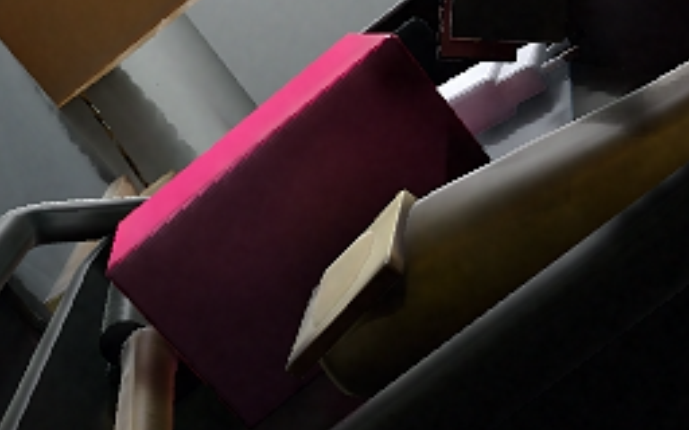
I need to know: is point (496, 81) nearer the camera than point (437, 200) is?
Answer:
nope
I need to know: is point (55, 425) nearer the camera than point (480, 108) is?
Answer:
yep
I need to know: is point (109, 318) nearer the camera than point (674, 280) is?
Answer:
nope
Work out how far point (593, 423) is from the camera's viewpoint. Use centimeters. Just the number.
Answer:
14.9
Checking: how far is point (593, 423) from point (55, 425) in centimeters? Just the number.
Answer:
20.7
